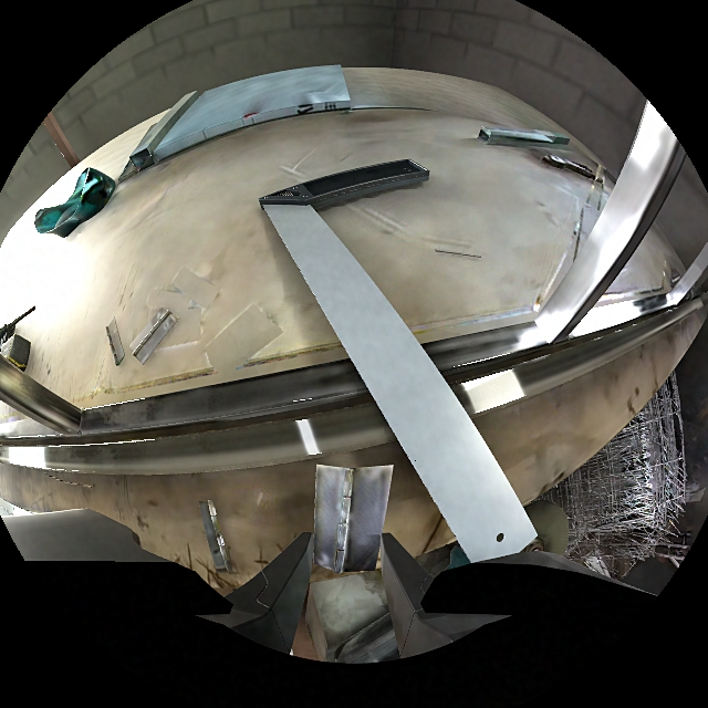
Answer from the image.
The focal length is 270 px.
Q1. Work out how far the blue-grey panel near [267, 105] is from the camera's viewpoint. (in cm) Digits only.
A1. 33.2

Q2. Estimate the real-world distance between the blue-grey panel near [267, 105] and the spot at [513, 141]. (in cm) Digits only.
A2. 48.6

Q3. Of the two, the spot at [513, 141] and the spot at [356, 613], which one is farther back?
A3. spot at [513, 141]

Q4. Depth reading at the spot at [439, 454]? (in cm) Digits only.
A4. 12.4

